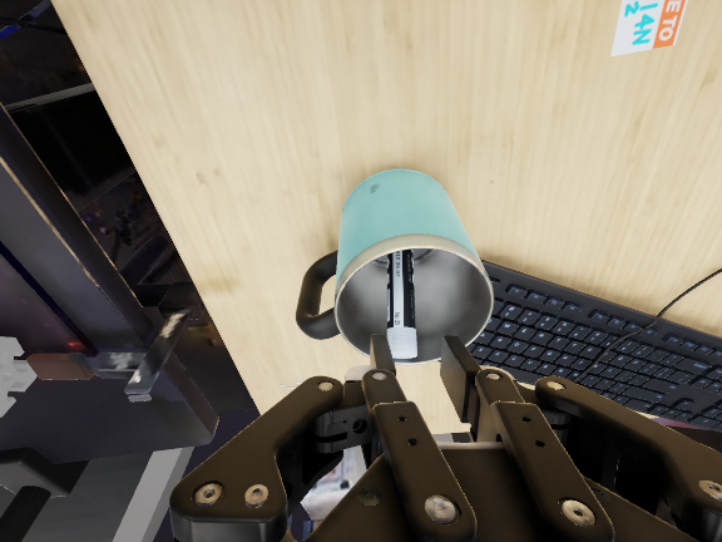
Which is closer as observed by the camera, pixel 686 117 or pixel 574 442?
pixel 574 442

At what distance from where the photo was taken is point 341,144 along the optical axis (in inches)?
10.12

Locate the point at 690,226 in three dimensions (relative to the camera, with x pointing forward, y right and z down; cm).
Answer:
(29.9, 27.6, -3.7)

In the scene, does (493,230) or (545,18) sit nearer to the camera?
(545,18)

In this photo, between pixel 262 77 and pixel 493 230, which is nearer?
pixel 262 77

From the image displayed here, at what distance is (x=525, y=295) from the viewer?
1.021 ft

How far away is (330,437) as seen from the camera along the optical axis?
117 mm

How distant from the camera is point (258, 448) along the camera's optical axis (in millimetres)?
87

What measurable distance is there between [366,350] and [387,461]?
0.454 feet

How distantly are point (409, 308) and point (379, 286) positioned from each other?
2.46 inches

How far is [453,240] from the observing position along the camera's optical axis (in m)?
0.18

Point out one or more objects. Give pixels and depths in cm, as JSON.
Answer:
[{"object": "marker", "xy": [397, 326], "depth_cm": 21.6}]

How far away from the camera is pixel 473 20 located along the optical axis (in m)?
0.21

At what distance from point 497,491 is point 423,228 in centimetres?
12.9

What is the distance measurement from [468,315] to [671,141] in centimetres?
20.1

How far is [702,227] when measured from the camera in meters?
0.30

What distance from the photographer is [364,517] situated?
7.2 cm

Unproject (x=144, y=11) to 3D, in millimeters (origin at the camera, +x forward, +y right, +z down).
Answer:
(211, -128, -153)
